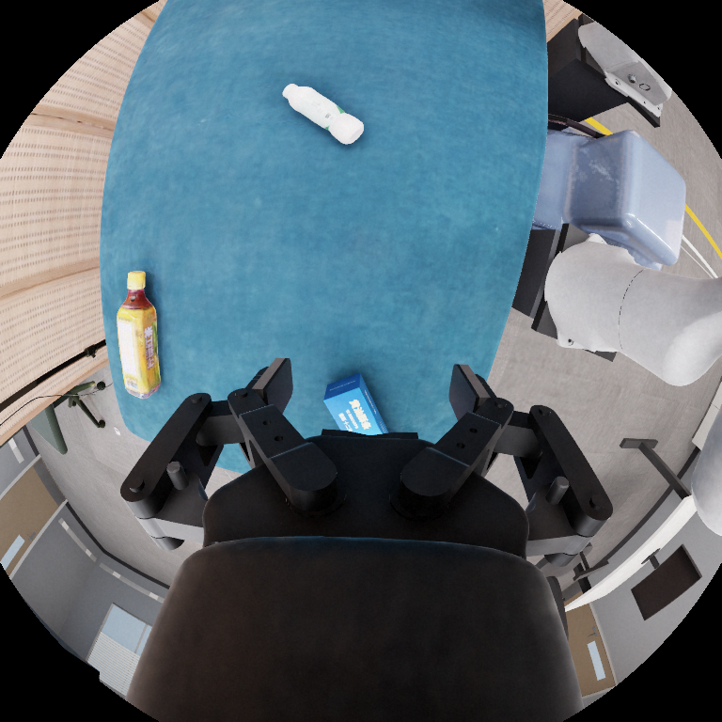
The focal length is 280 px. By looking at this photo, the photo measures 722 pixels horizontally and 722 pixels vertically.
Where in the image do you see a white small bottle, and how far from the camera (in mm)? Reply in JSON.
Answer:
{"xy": [352, 125], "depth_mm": 249}

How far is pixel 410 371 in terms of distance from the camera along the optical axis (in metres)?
0.411

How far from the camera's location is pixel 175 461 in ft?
0.229

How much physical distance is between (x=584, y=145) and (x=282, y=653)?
2.352 ft

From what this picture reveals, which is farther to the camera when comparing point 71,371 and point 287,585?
point 71,371

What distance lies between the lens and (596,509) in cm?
4.9

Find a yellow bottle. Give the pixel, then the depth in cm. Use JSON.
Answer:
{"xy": [137, 320], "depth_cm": 33.7}

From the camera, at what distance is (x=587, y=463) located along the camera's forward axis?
0.215ft

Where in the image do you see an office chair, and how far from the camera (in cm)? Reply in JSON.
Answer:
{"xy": [50, 417], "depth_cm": 91.5}

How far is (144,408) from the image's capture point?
0.470 metres

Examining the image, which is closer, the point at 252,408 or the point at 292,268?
the point at 252,408

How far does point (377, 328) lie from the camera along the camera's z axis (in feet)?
1.269

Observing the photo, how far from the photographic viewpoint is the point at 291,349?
40.4cm

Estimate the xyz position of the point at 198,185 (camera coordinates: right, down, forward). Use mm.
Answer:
(-232, -251, 307)

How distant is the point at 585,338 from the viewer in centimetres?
29.4

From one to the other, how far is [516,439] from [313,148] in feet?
1.246

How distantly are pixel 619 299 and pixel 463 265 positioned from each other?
20.4 cm

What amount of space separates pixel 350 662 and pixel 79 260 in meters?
1.243

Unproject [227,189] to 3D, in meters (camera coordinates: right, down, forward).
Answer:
(-0.184, -0.236, 0.312)

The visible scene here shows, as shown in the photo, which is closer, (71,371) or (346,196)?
(346,196)
